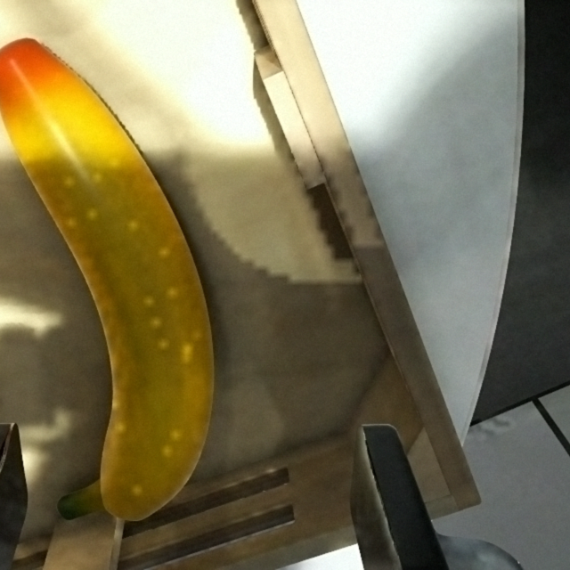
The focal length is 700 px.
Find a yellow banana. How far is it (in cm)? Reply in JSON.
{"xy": [159, 273], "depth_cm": 21.3}
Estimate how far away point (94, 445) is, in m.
0.279
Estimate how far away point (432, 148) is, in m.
0.232
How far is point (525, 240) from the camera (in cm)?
105.1
